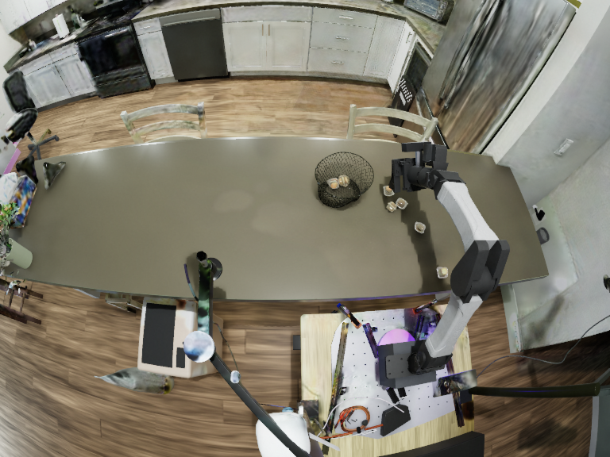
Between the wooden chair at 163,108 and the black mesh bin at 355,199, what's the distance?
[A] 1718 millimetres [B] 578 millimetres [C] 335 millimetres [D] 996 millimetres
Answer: D
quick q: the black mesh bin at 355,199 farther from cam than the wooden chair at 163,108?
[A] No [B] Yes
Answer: A
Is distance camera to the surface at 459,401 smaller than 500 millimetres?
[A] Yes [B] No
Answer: B
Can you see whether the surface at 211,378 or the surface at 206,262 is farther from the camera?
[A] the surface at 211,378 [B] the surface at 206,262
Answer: A
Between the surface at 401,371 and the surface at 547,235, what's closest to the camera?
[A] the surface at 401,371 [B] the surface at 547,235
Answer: A
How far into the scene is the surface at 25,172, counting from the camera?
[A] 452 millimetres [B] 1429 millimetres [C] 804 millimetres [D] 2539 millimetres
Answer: C
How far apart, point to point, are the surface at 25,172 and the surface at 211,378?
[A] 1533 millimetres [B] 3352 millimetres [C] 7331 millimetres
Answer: A
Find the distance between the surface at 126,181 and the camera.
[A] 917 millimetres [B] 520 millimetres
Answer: A
